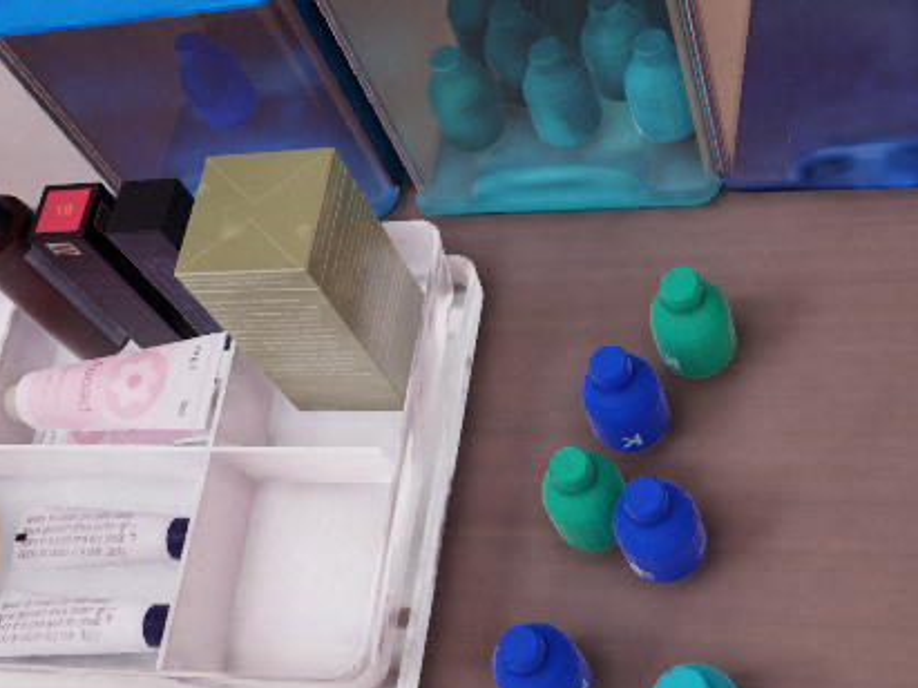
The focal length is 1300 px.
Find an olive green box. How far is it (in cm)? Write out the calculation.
Pixel: (362, 300)
Edge pixels: (220, 156), (378, 410)
Size in the image = √((378 − 220)² + (410 − 156)²) = 299 px
True size ≈ 10.5 cm
Distance from the camera = focal length × true size / size in the image = 1300 × 10.5 / 299 = 45.7 cm
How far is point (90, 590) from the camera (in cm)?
47.1
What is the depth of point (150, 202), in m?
0.437
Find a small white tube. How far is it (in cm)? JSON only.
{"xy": [101, 622], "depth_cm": 44.5}
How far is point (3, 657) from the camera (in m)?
0.469
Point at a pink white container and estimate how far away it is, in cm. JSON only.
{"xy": [92, 392], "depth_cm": 47.2}
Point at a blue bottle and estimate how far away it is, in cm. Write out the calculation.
Pixel: (682, 534)
Edge pixels: (622, 549), (701, 518)
Size in the image = √((701 − 622)² + (549 − 518)²) = 85 px
True size ≈ 2.6 cm
Distance from the camera = focal length × true size / size in the image = 1300 × 2.6 / 85 = 39.8 cm
